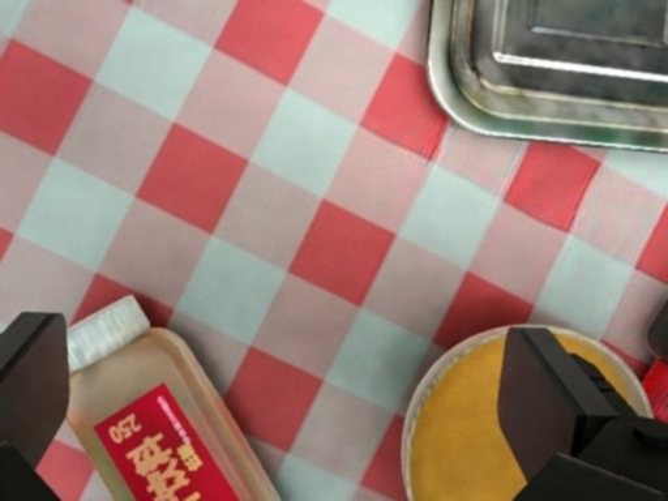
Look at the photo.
**Question:** What depth does the camera see the surface at x=441, y=359 at? [cm]
**Answer:** 33.3cm.

**Question:** What depth does the camera see the surface at x=611, y=363 at? [cm]
**Answer:** 33.8cm.

**Question:** What depth does the camera see the surface at x=574, y=415 at? [cm]
**Answer:** 11.1cm.

**Question:** What depth does the camera see the surface at x=457, y=459 at? [cm]
**Answer:** 33.6cm.

